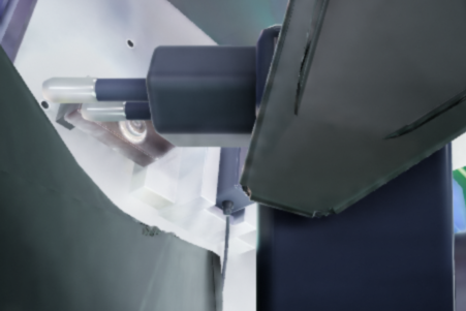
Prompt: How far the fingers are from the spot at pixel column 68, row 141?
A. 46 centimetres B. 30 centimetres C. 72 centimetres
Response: B

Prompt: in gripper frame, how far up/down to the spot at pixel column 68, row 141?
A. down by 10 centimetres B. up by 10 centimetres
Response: A

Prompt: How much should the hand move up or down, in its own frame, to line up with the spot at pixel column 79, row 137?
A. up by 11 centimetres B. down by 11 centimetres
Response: B

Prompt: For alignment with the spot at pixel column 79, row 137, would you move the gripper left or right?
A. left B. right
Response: A

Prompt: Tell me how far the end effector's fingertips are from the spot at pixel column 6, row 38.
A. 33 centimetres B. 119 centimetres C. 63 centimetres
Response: A

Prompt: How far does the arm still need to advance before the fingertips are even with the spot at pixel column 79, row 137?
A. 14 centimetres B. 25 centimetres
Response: B

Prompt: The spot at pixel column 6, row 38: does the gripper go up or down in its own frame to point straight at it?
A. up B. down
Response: B

